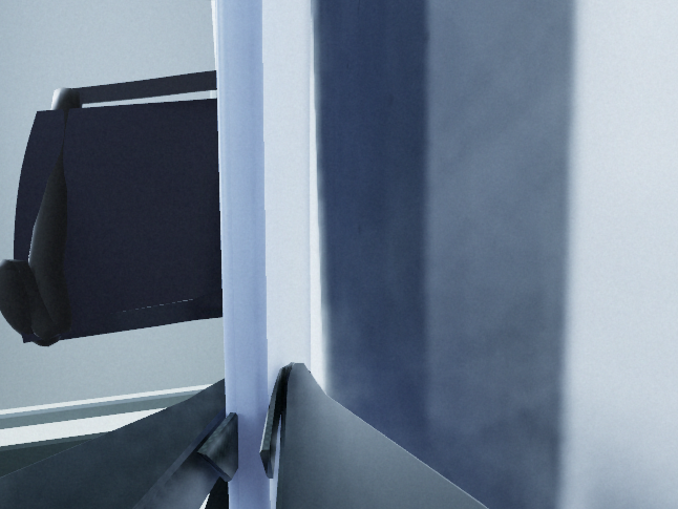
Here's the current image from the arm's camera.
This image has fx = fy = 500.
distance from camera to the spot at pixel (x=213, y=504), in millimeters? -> 98 mm
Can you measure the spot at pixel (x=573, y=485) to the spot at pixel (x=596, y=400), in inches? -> 0.8 in
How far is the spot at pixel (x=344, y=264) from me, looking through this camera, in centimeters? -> 26.2 cm
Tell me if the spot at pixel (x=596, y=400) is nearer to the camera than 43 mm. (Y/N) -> N
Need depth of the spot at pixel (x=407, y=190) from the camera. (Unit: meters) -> 0.177 m
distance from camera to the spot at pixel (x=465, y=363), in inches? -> 5.7 in
